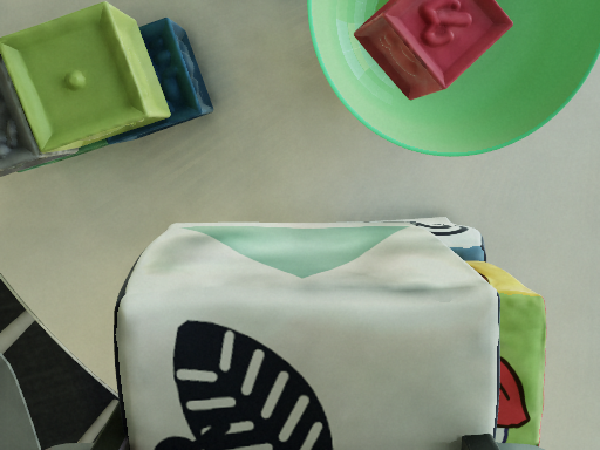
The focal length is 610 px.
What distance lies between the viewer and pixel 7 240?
399 mm

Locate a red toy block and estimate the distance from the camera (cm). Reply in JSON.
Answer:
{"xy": [451, 34], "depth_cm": 32.7}

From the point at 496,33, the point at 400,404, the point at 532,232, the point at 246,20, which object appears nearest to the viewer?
the point at 400,404

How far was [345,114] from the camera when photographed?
0.390 metres

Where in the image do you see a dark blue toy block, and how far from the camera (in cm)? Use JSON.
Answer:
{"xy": [165, 43], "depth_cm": 32.8}

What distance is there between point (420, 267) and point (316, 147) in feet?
0.867

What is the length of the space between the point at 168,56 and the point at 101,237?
0.136 meters

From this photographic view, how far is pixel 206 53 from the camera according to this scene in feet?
1.247

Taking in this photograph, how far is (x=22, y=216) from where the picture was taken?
1.300 ft

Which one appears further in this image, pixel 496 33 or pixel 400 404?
pixel 496 33

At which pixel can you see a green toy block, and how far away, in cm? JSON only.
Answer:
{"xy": [94, 144], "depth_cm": 33.4}

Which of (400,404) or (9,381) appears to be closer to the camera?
(400,404)

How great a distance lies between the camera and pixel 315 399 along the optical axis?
4.79 inches

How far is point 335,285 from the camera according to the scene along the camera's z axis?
0.411 ft

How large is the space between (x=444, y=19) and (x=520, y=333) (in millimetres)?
172

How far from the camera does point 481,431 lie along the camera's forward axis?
125 millimetres

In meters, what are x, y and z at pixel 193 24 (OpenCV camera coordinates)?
(-0.066, -0.124, 0.377)

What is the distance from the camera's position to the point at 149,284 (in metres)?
0.125

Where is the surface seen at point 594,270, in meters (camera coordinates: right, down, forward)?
(0.201, 0.031, 0.416)

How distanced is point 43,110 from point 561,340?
35.9 centimetres
